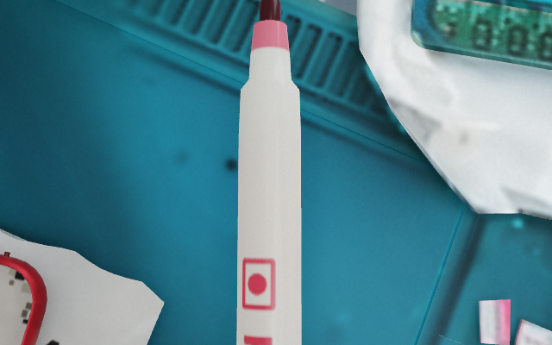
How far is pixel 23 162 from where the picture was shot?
6.23 inches

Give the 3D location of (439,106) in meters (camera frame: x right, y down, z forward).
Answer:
(0.045, -0.018, 0.157)

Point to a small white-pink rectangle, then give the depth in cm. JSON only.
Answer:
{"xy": [495, 335], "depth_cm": 15.3}

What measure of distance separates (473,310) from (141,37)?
0.390 ft

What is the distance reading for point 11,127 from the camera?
6.28 inches

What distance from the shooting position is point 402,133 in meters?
0.162

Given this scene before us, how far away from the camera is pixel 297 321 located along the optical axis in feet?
0.347

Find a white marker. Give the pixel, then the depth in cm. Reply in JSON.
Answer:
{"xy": [260, 116], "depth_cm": 10.7}

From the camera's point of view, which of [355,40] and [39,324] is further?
[355,40]

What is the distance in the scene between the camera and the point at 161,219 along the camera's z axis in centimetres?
15.7

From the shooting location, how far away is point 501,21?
16.1 cm

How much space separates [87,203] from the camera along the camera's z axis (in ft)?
0.516

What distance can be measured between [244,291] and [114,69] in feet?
0.283

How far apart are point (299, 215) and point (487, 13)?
0.092 meters

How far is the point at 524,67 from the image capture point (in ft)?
0.531

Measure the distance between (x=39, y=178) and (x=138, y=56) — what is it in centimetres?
4.3

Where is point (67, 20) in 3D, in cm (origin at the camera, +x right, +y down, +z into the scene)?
(-5.9, -4.3, 16.4)
